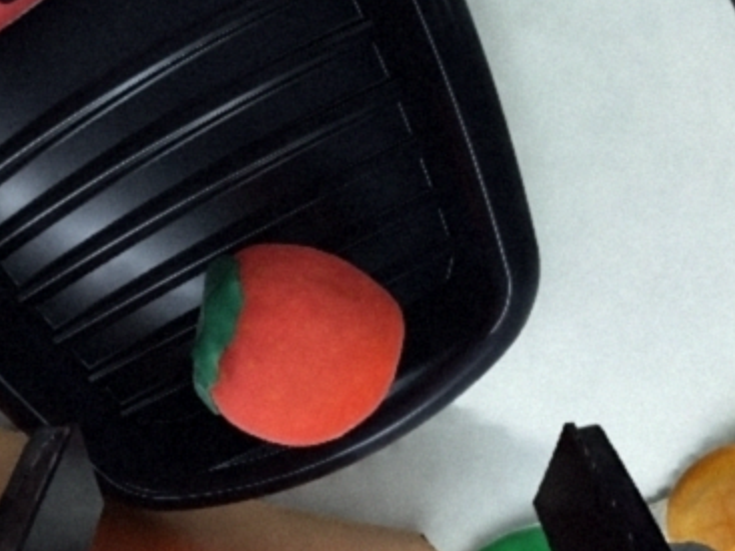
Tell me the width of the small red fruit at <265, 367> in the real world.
5.0 centimetres
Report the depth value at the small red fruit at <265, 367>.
11.6 centimetres
